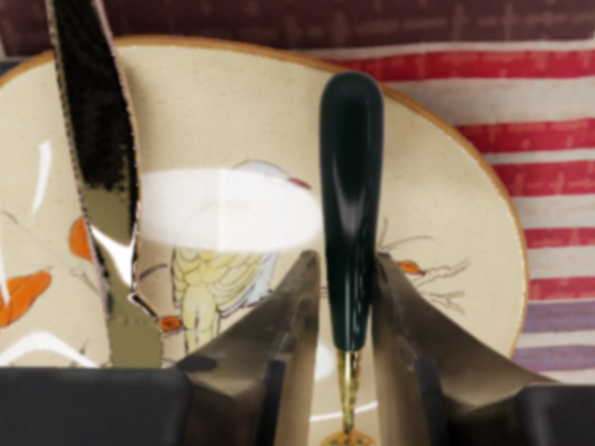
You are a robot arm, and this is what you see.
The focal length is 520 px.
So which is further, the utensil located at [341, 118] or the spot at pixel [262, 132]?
spot at pixel [262, 132]
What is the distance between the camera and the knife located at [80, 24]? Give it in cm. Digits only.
12.8
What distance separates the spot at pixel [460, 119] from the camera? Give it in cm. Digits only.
16.5
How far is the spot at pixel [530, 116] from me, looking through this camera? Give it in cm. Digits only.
16.3
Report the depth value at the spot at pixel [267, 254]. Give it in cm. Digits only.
18.7
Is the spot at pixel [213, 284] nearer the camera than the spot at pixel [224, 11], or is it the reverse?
spot at pixel [224, 11]
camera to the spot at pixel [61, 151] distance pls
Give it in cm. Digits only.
16.5
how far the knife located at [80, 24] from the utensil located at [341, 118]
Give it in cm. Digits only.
6.9
